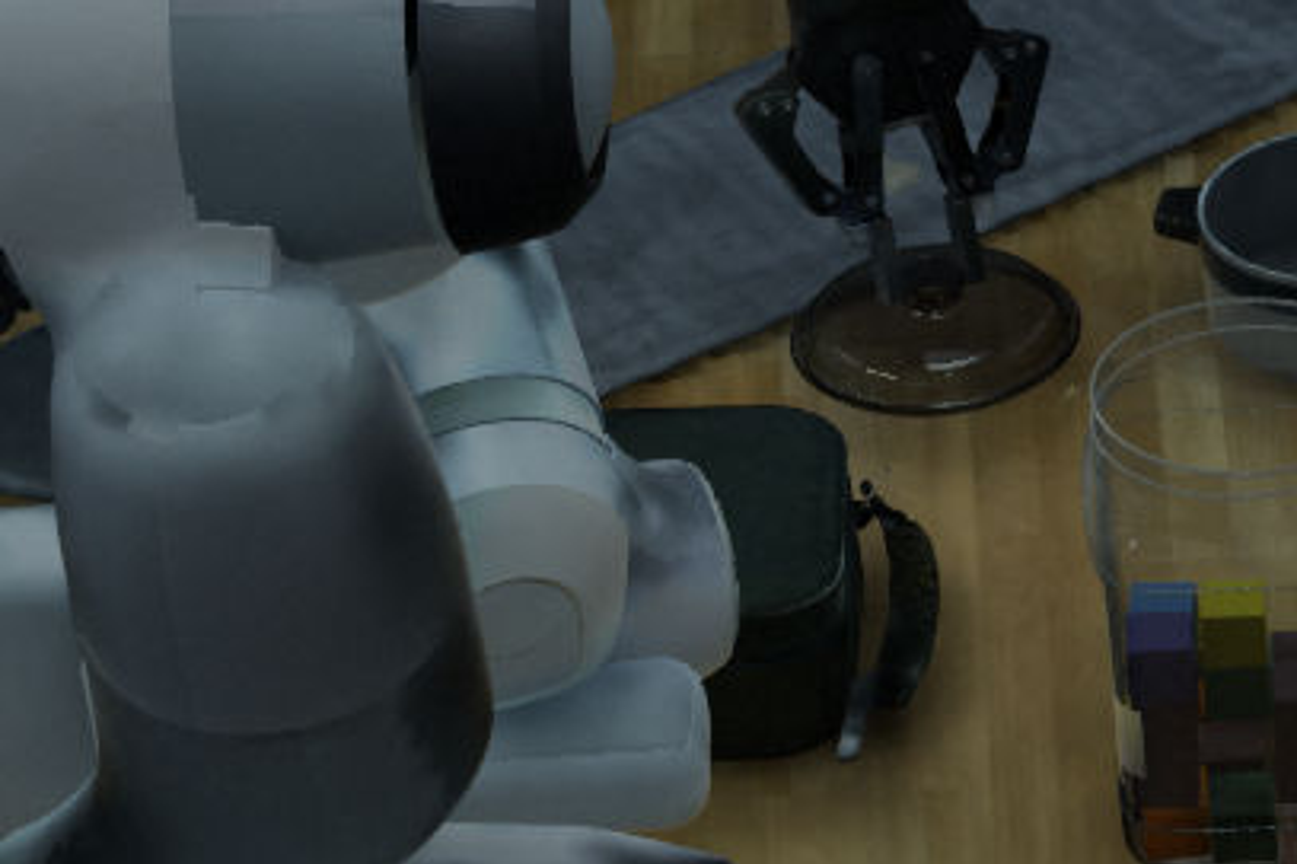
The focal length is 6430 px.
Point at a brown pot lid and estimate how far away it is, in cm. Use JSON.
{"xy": [970, 355], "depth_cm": 272.1}
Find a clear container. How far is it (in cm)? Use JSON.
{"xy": [1187, 483], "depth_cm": 239.6}
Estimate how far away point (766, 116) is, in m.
2.71
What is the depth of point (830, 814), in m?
2.54
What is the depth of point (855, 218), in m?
2.73
